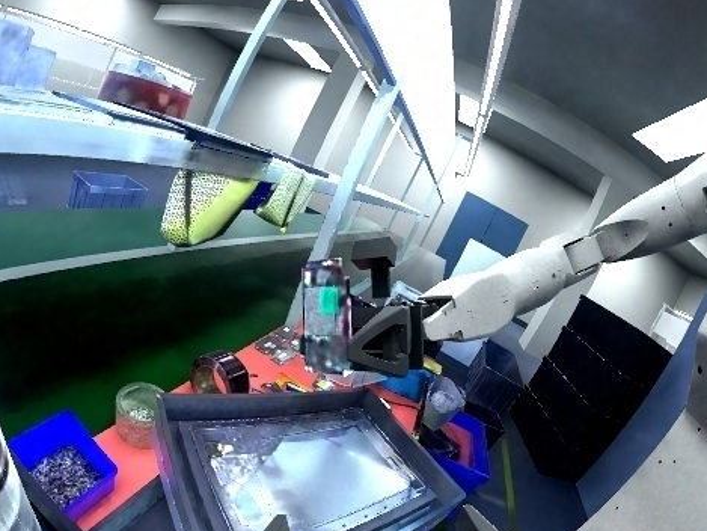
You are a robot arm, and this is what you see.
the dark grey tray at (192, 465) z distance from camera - 10 in.
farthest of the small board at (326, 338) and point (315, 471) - Point (315, 471).
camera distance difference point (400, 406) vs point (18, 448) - 24 in.
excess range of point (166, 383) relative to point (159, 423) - 11 in.
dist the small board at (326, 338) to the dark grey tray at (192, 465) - 7 in.
